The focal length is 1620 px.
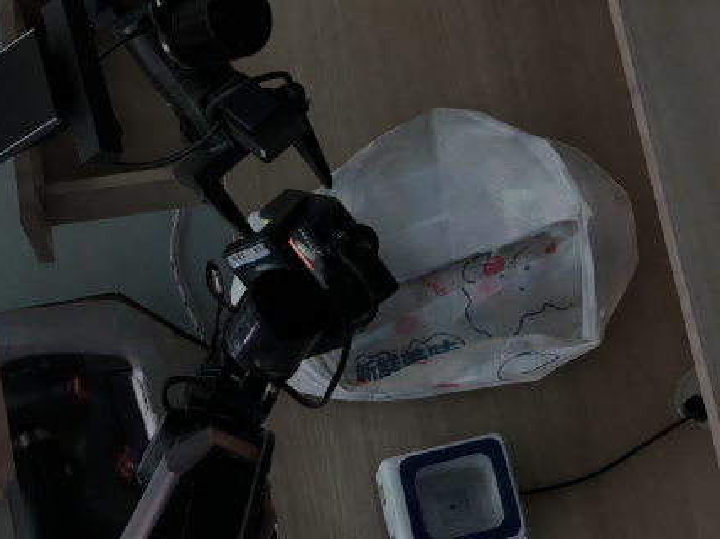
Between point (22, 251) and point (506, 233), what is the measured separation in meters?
1.002

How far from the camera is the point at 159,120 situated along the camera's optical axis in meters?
1.676

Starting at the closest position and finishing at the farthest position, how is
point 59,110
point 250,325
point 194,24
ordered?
point 59,110 → point 250,325 → point 194,24

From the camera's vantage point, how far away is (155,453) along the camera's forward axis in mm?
1064

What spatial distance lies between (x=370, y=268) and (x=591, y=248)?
304mm

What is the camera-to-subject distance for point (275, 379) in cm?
110.6

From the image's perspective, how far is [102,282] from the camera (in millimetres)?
2258

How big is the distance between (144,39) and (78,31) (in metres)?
0.263

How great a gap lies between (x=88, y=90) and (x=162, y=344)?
108.9 centimetres

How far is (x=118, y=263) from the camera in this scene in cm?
226.7

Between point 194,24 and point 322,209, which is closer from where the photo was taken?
point 194,24

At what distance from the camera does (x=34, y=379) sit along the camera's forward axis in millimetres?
2017

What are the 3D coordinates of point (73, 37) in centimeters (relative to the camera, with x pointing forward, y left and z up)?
(93.0, 16.5, 13.3)

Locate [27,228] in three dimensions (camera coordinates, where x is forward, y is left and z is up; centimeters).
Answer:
(154.6, 31.7, 3.9)

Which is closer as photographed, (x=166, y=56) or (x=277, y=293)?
(x=277, y=293)

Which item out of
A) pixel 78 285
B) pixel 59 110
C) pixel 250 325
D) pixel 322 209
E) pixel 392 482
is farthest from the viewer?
pixel 78 285

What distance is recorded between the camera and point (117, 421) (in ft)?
6.574

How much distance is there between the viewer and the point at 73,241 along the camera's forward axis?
2.275 metres

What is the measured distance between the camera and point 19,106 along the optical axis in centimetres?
92.5

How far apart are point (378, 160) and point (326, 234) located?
0.235 metres

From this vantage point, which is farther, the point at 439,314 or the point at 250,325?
the point at 439,314

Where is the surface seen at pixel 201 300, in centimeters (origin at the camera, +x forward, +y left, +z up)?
(225.4, 22.1, -4.3)

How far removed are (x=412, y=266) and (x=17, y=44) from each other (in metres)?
0.613
